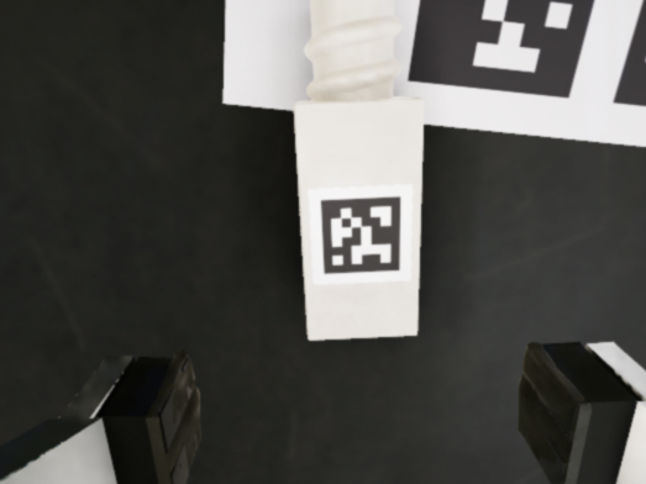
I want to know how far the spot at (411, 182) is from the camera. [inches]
Close to 4.3 in.

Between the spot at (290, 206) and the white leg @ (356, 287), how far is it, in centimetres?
Estimated: 3.8 cm.

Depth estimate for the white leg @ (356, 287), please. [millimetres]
Roughly 117 mm.

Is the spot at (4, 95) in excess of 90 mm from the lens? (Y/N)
Y

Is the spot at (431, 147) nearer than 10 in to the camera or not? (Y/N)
Y

